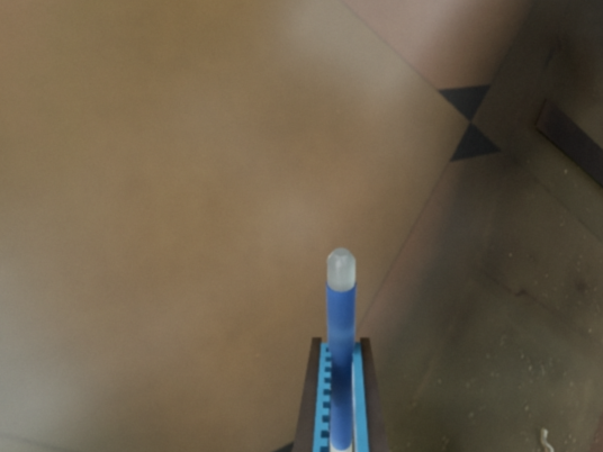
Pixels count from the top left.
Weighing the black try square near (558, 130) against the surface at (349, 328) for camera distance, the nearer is the surface at (349, 328).
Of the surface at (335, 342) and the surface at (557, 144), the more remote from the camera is the surface at (557, 144).
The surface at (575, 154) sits 23 cm from the camera.
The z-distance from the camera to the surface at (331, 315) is 10 cm.
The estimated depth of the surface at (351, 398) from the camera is 12 cm.
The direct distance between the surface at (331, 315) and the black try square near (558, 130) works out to 29 cm.
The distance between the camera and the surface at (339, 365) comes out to 11 cm.
